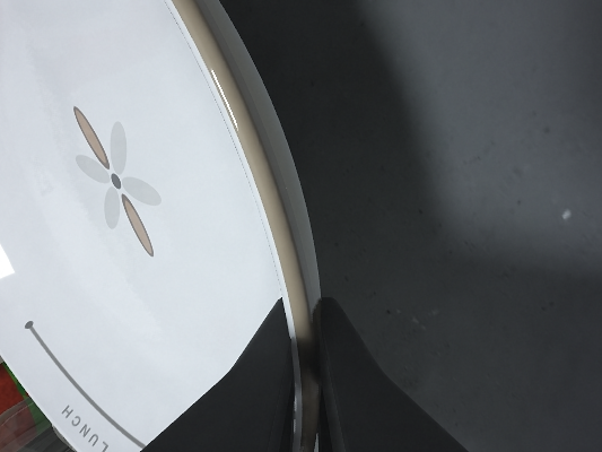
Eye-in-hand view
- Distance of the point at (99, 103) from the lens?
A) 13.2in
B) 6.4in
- B
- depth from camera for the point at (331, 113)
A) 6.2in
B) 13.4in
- A
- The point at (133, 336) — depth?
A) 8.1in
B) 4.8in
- A
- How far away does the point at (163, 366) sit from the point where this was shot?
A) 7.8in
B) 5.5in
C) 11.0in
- A
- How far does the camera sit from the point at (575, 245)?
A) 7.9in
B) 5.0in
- B
